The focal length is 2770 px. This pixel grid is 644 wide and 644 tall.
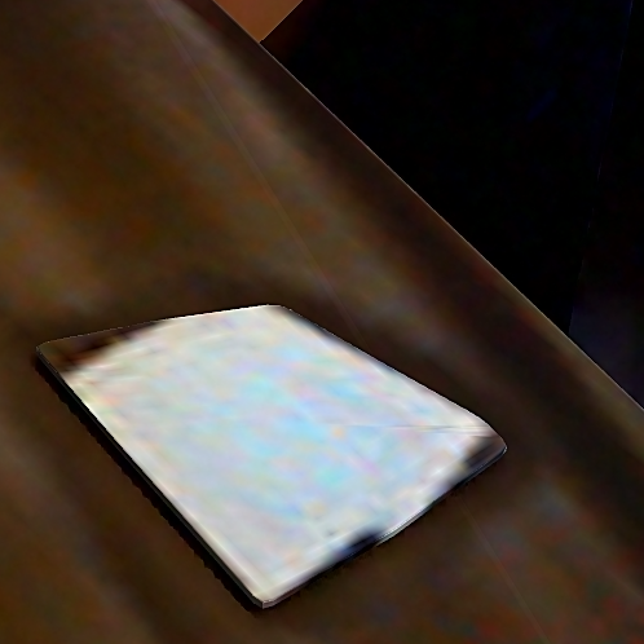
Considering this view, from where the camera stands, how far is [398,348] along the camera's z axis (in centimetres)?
40.3

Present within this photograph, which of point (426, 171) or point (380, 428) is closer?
point (380, 428)

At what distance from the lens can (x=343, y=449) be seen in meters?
0.388

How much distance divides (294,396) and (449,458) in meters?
0.024

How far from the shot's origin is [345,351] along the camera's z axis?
0.400 meters

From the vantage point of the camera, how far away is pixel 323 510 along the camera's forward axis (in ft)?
1.251

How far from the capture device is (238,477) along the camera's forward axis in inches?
15.11

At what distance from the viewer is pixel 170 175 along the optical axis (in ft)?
1.387

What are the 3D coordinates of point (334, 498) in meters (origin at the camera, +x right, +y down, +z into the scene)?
(0.002, 0.024, 0.383)

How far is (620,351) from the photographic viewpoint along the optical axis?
101.0 centimetres

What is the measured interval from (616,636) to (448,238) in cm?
7.4

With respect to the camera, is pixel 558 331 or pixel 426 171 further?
pixel 426 171

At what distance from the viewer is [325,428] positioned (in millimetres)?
390

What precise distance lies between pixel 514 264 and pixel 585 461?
401 millimetres

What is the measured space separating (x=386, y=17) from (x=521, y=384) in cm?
28.0

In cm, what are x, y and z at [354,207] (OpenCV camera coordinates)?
(0.5, -1.7, 42.1)

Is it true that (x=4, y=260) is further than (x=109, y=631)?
Yes
